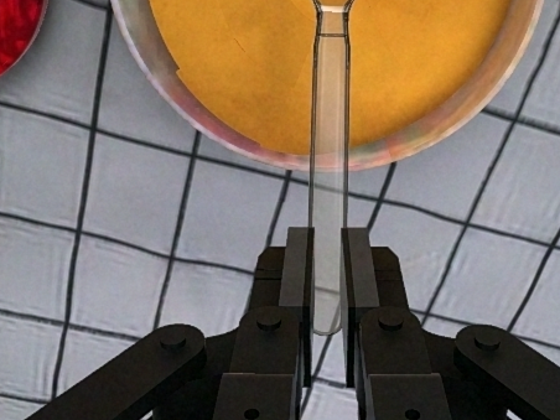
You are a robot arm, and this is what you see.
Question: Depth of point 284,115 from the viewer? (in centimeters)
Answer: Point 284,115 sits about 21.1 centimeters away.

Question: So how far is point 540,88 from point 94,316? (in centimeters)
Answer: Looks like 20.8 centimeters.

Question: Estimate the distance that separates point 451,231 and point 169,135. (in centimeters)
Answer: Around 12.0 centimeters.

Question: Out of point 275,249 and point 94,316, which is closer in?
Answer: Closer: point 275,249

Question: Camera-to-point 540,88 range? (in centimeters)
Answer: 25.8 centimeters from the camera.

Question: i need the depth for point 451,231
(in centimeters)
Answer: Maybe 28.8 centimeters.

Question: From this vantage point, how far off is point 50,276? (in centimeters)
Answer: It's about 30.4 centimeters away.

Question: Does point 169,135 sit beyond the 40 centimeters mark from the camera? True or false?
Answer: false

